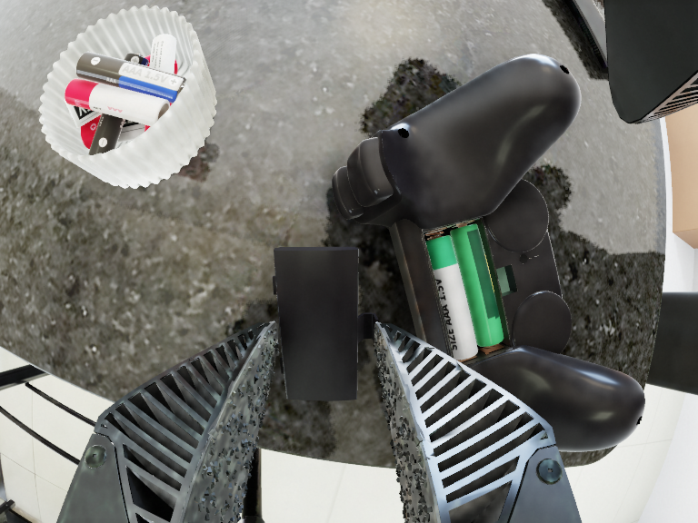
Which is the more faraway one, the black bar stool at pixel (24,374) or the black battery cover at pixel (314,361)?
The black bar stool is further.
Tell me how far into the scene the spot at pixel (224,75) sits, measured from the camera. Measure in mm.
Depth: 139 millimetres.
What's the 3D distance the spot at pixel (224,75) to the black battery cover at pixel (314,361) in mm?
About 130 millimetres apart.
What is the depth value of the spot at pixel (533,405) in mm?
I'd say 107 millimetres.
Say the depth of the spot at pixel (557,208). Measure in mm.
I'd say 163 millimetres.
The spot at pixel (331,438) and the spot at pixel (415,5): how much farther off is the second one in mm?
It's 21 millimetres farther away.
Distance of the spot at pixel (62,333) relative to the black bar stool at pixel (24,374) in mm?
Roughly 284 millimetres in a straight line.
The spot at pixel (331,438) to the spot at pixel (415,5), how far in mm?
I'd say 223 millimetres.
